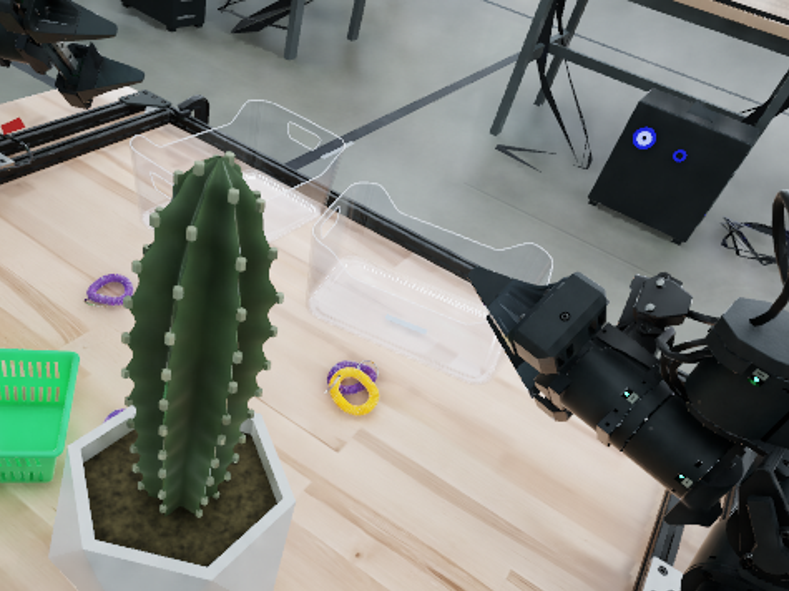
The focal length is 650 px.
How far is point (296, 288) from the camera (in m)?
0.799
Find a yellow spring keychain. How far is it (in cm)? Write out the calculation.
Pixel: (343, 404)
Edges: (334, 373), (371, 410)
Size in the image = sqrt((371 - 334)**2 + (410 - 373)**2) = 52 px
True size ~ 5.4 cm
Depth = focal length * true size / size in the image = 650 * 5.4 / 52 = 67.5 cm
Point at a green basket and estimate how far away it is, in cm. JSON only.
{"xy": [15, 435], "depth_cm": 57.2}
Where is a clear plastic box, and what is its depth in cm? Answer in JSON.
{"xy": [374, 273], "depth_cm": 84.4}
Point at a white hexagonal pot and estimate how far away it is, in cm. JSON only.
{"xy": [183, 444], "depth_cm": 34.4}
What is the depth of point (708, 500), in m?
0.415
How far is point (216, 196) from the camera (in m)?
0.241
